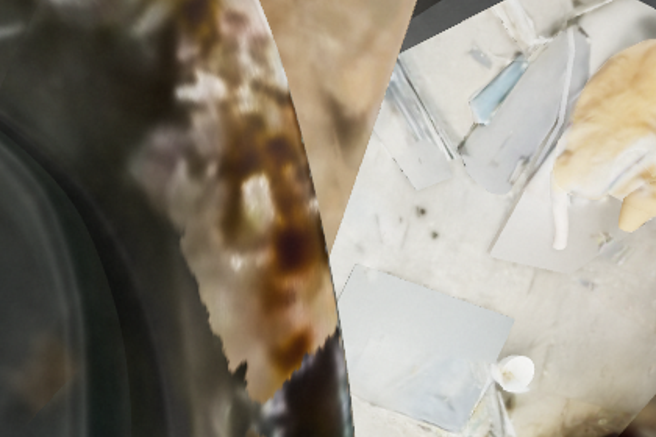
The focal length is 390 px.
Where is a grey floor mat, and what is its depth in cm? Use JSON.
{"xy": [427, 376], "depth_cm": 123.4}
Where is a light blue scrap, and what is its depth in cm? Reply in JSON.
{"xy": [494, 91], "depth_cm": 105.8}
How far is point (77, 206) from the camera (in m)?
0.09
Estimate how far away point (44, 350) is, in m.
0.11
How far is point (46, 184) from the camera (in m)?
0.09
